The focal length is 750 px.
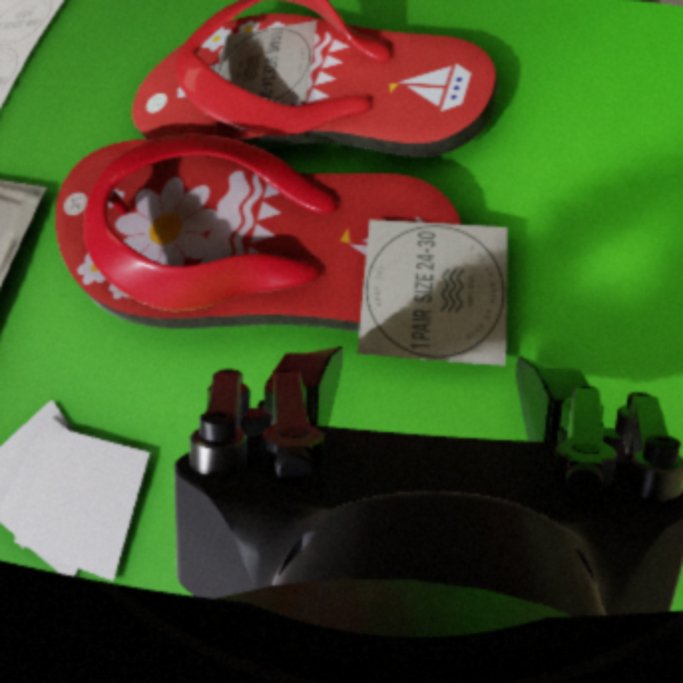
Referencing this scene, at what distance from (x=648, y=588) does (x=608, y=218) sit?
0.559 ft

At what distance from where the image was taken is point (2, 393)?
307 millimetres

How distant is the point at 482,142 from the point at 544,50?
0.178 ft

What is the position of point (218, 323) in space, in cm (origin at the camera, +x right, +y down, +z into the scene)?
(-4.4, -0.6, 27.0)

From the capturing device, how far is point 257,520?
117 millimetres

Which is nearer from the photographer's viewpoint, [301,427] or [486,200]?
[301,427]

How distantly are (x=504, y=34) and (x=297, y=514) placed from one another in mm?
259

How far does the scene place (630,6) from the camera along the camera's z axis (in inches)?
11.41

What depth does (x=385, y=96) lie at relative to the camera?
0.960 ft

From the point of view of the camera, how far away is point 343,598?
5.3 cm

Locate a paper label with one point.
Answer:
[441, 311]

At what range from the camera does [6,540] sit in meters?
0.28

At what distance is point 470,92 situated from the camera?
28.1 centimetres

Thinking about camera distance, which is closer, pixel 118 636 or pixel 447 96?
pixel 118 636

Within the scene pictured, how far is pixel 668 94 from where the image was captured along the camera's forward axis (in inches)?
10.55

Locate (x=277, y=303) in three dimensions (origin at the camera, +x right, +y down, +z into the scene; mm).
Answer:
(-22, -13, 263)

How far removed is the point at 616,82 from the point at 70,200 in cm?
23.2

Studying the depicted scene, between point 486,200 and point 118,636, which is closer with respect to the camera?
point 118,636
